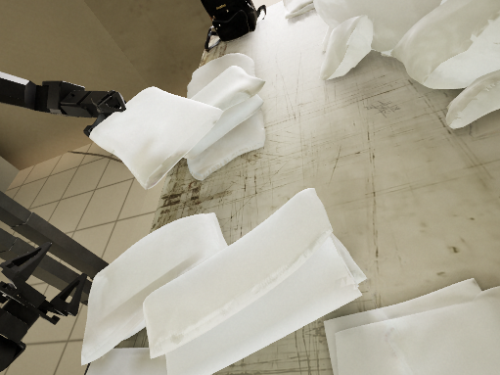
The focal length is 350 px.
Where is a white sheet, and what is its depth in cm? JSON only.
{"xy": [246, 130], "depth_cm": 120.8}
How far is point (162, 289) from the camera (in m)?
0.593
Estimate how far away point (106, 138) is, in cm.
85.4
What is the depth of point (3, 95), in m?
1.005
